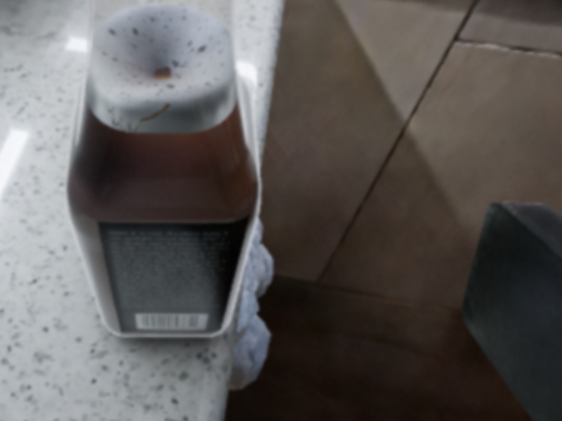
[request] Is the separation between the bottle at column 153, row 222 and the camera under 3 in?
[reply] nope
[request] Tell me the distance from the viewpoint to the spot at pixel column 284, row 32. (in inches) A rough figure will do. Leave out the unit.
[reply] 23
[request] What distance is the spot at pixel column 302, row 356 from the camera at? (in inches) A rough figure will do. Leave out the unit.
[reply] 45
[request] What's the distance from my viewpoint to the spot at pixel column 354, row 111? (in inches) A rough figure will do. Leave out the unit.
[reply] 27
